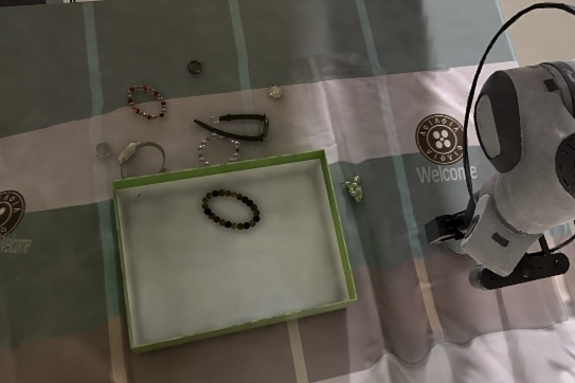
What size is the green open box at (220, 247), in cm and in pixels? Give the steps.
Actual span ≈ 28.8 cm
Edge pixels: (121, 267), (340, 223)
Span in the image = √((340 - 121)² + (267 - 223)²) = 223 px
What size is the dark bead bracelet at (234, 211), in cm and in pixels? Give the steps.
Actual span ≈ 8.3 cm
Edge pixels: (202, 200), (260, 220)
Span in the image = √((260 - 202)² + (220 - 200)²) = 61 px
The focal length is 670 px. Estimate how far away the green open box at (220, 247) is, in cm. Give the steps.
Distance from the camera = focal length × actual span / span in the image = 670 × 28.8 / 223 = 86.5 cm
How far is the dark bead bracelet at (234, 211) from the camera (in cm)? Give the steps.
Distance from the camera = focal length × actual span / span in the image = 670 × 8.3 / 61 = 91.2 cm
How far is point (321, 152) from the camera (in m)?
0.916
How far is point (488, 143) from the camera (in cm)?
73.1
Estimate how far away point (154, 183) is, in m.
0.872
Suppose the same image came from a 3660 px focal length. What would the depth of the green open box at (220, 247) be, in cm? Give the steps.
Distance from the camera = focal length × actual span / span in the image = 3660 × 28.8 / 223 = 472.7 cm
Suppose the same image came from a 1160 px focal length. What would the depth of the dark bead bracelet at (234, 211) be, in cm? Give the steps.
Distance from the camera = focal length × actual span / span in the image = 1160 × 8.3 / 61 = 157.8 cm
